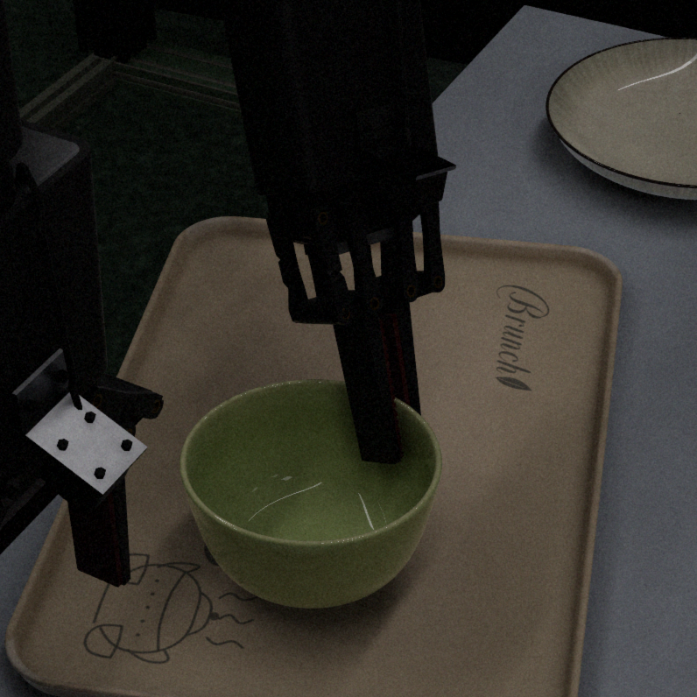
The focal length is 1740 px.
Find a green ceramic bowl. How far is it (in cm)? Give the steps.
Position in the image: (271, 451)
Edges: (181, 451), (424, 528)
Span in pixels = √((424 - 181)² + (528 - 451)²) = 255 px
Actual span ≈ 12.1 cm
Distance = focal length × actual span / span in pixels = 1740 × 12.1 / 255 = 82.6 cm
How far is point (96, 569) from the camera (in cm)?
71.6
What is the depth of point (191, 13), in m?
2.54
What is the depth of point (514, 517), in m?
0.88
